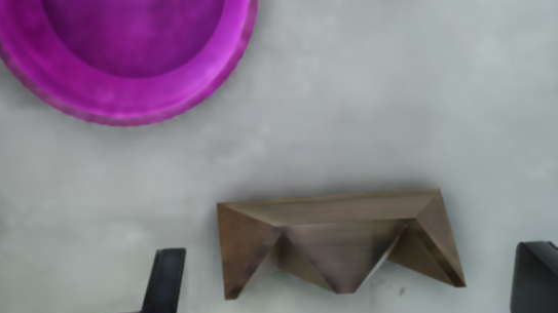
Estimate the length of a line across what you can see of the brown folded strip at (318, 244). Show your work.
True span ≈ 6.3 cm
Edges: (220, 250), (454, 237)
Span in the image = √((454 - 220)² + (250 - 237)²) = 234 px
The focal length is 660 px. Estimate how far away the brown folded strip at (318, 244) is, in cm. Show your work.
Distance = focal length · true span / span in the image = 660 · 6.3 / 234 = 17.8 cm
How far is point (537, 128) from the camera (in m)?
0.184
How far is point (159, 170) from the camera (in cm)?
18.5
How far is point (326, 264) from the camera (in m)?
0.171
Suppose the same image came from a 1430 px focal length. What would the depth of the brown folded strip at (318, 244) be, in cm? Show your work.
Distance = focal length · true span / span in the image = 1430 · 6.3 / 234 = 38.5 cm
